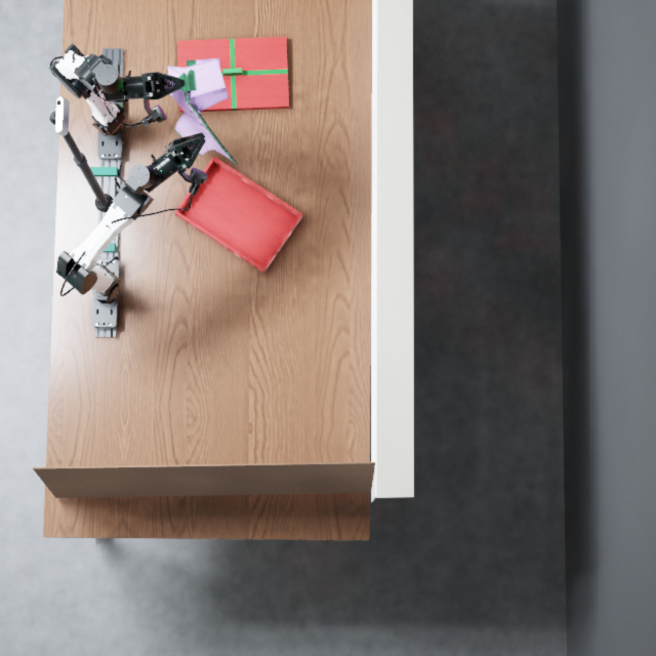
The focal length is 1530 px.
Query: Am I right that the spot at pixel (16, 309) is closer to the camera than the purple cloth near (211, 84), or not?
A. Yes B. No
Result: B
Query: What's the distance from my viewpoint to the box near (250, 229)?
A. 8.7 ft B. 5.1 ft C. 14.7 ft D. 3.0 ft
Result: C
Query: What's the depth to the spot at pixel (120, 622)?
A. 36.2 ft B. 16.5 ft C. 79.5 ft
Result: B
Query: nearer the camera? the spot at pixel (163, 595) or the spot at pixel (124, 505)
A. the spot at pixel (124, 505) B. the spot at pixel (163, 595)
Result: A
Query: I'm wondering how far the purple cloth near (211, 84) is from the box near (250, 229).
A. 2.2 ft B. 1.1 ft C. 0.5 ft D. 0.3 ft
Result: A
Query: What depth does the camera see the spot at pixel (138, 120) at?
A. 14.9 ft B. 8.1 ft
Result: A
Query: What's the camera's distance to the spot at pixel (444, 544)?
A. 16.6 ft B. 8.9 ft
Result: A
